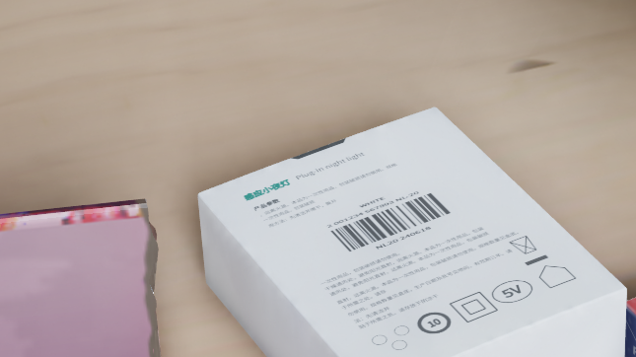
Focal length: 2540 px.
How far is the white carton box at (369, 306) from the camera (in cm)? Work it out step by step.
Actual size ~ 6.7 cm
Opposite edges: (262, 351), (562, 226)
Size in pixels = sqrt((562 - 262)**2 + (351 - 226)**2) = 325 px
Distance = focal length * actual size / size in pixels = 2540 * 6.7 / 325 = 52.4 cm
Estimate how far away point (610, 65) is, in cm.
61.6
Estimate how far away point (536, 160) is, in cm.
58.5
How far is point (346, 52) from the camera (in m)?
0.62
